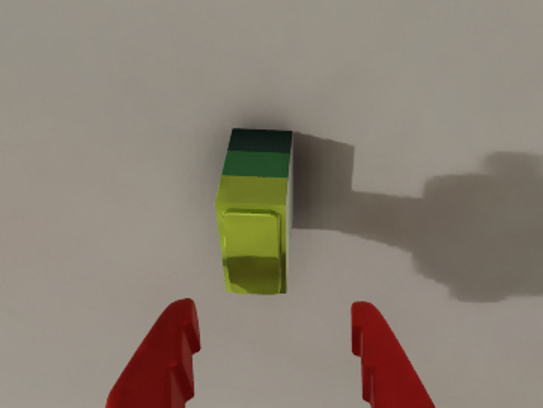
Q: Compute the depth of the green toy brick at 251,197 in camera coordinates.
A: around 12.7 cm
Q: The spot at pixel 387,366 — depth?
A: around 10.3 cm
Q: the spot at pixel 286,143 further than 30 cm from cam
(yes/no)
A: no
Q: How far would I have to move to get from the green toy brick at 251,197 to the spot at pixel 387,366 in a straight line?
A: around 4.8 cm
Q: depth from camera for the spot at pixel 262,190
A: around 12.9 cm
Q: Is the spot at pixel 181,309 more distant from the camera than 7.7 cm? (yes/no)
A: yes
